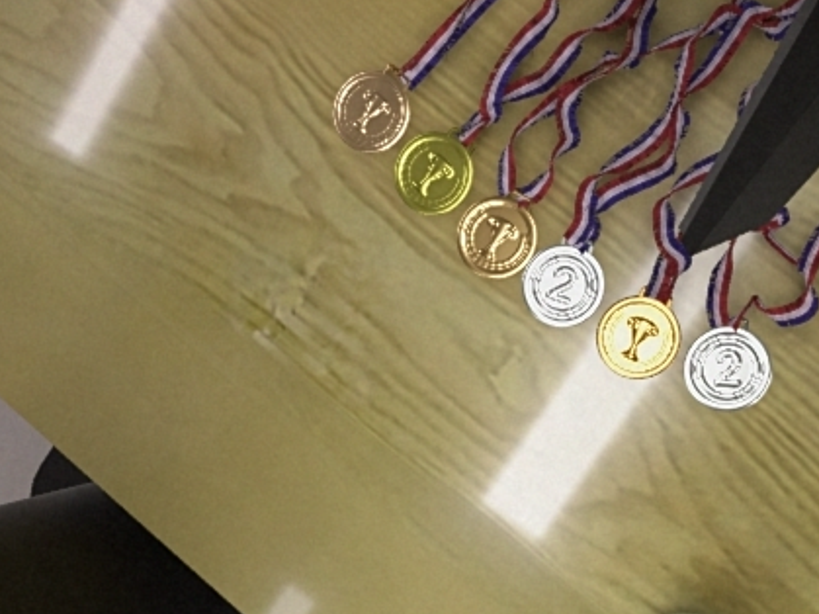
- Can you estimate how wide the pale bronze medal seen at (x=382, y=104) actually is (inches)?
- It measures about 1.5 inches.
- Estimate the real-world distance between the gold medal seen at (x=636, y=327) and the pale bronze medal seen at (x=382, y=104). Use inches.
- Roughly 6.2 inches in a straight line.
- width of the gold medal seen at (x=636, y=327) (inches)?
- Around 1.5 inches, I'd say.
